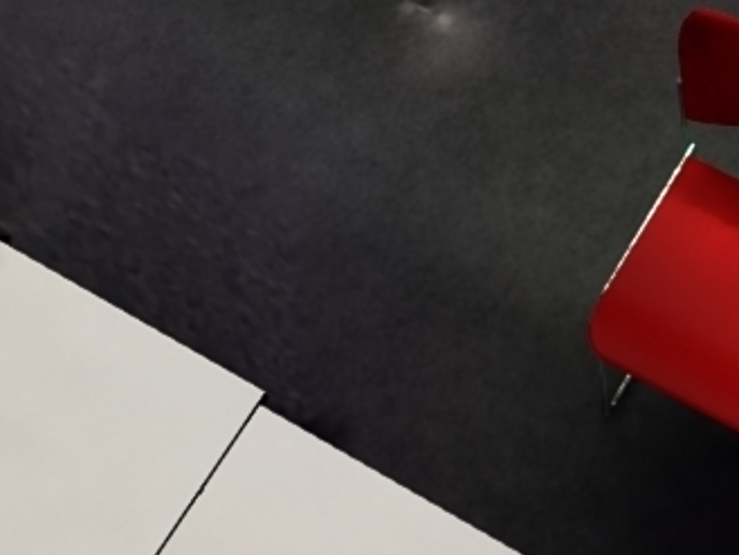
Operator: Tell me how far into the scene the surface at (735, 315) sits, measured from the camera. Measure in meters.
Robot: About 2.39 metres
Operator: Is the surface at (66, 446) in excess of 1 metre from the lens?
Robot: Yes
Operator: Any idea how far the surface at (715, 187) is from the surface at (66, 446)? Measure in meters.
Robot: About 1.07 metres
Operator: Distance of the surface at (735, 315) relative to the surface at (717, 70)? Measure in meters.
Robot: About 0.38 metres
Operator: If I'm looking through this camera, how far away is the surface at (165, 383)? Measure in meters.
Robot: About 2.26 metres
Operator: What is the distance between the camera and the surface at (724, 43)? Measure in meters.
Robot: About 2.26 metres
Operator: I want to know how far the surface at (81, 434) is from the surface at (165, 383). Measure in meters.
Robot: About 0.14 metres
